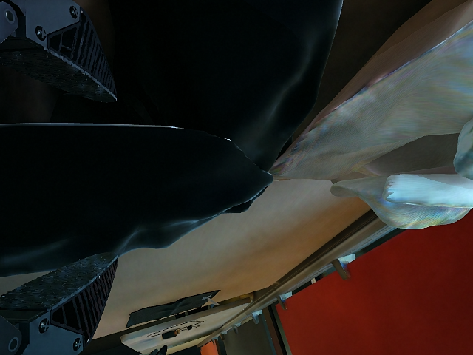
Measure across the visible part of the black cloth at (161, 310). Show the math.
Real size ≈ 31.4 cm
Edge pixels: (128, 319), (211, 299)
Size in pixels = √((211 - 128)² + (319 - 299)²) = 85 px
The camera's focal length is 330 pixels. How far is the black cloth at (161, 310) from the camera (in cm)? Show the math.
Depth = focal length × real size / size in pixels = 330 × 31.4 / 85 = 121.9 cm
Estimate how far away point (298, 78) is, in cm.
23.3
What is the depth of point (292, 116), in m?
0.264
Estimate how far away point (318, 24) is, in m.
0.219
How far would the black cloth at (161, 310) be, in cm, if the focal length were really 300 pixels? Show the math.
Depth = focal length × real size / size in pixels = 300 × 31.4 / 85 = 110.8 cm
